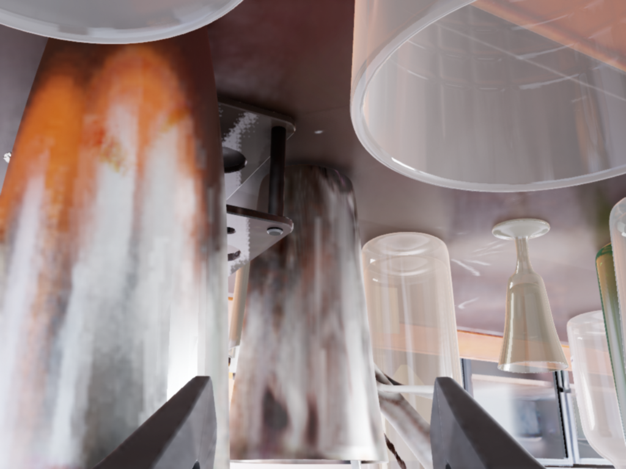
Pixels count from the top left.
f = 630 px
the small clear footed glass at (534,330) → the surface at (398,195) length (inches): 5.2
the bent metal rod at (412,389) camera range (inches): 16.3
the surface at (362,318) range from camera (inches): 14.1
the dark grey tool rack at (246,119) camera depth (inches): 12.8
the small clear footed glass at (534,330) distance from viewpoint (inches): 17.0
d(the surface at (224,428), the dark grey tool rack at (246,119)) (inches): 7.0
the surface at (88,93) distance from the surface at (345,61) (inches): 4.9
